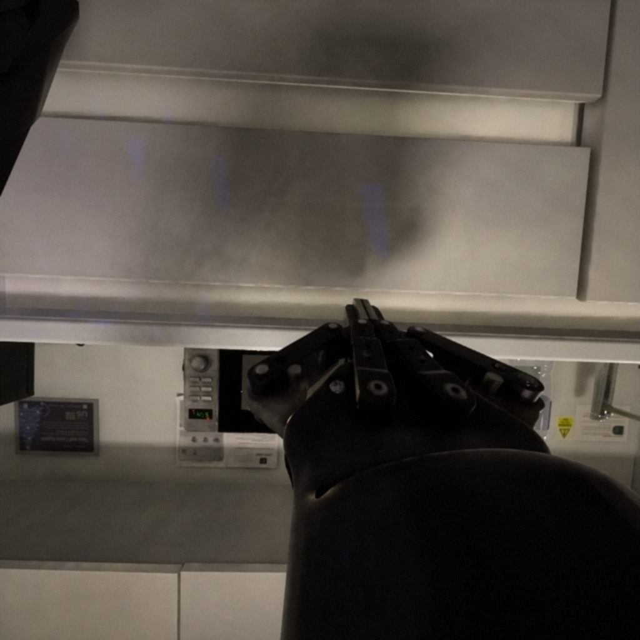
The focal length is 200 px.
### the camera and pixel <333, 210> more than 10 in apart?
nope

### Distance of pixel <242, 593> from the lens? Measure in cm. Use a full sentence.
Pixel <242, 593> sits 51.6 cm from the camera.

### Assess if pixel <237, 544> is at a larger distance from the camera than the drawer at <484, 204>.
yep

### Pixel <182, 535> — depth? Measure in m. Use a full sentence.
The z-distance from the camera to pixel <182, 535> is 0.610 m.

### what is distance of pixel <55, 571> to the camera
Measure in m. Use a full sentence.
Looking through the camera, pixel <55, 571> is about 0.506 m away.

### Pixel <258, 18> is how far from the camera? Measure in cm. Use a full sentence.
From where the picture was taken, pixel <258, 18> is about 18.6 cm away.

